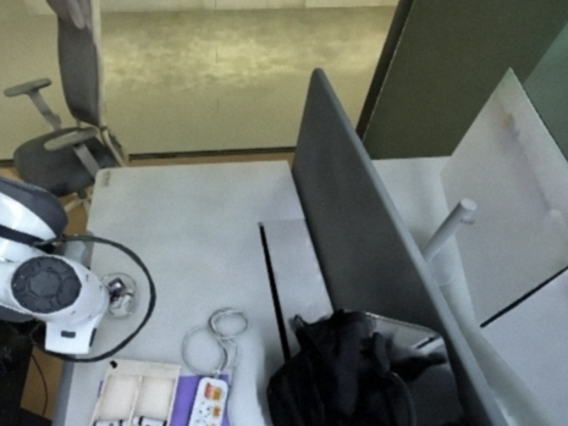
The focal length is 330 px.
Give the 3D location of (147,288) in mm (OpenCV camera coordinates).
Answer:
(-426, 236, 947)

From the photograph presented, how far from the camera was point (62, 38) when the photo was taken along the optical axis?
5.414ft

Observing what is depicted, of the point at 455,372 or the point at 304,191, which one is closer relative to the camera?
the point at 455,372

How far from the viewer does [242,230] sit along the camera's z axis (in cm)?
116.7

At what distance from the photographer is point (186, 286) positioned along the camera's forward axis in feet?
3.197

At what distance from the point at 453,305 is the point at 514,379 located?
0.240 metres

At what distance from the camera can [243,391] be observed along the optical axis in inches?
30.97

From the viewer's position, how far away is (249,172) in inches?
54.48

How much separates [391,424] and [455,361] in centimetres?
14.4

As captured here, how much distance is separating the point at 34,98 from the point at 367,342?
2078mm

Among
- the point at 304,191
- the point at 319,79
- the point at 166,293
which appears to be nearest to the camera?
the point at 166,293

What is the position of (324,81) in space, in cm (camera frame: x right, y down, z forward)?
(10.3, -37.3, 109.0)

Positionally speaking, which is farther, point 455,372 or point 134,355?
point 134,355

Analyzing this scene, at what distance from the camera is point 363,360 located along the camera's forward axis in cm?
53.0

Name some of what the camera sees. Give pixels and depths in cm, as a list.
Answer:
- white power strip (204, 414): 71.1 cm
- light wooden divided tray (154, 386): 75.1 cm
- grey chair (76, 6): 132.3 cm
- black backpack (382, 394): 50.3 cm

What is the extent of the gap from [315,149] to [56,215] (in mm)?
858

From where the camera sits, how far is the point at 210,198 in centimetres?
125.3

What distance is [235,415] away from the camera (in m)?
0.742
